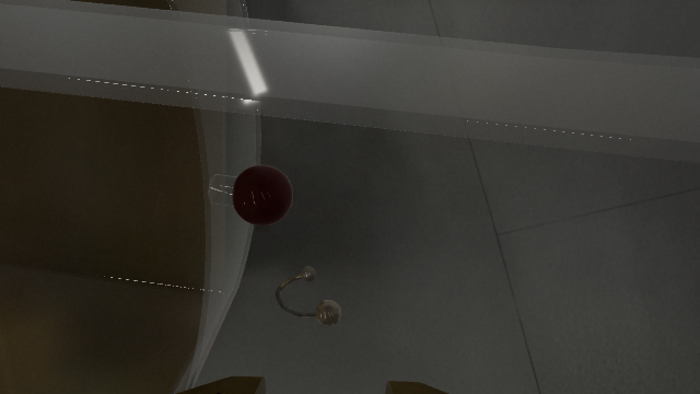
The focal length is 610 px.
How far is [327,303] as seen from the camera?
0.374 ft

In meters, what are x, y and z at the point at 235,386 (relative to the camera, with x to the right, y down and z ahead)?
(-0.016, 0.026, 0.085)

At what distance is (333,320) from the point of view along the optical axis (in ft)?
0.372

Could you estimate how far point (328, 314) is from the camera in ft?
0.370

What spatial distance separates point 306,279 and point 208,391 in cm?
2.9

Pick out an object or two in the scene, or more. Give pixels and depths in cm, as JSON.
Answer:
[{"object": "small curved hook", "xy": [331, 314], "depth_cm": 11.3}]

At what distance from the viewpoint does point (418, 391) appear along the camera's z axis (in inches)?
3.38

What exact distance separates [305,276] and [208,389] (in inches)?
1.11

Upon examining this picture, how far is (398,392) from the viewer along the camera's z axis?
0.280 feet

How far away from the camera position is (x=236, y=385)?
0.280ft

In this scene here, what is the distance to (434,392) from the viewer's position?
86 mm

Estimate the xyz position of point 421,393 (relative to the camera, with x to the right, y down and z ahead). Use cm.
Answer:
(1.0, 2.7, 8.5)

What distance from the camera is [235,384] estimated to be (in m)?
0.086
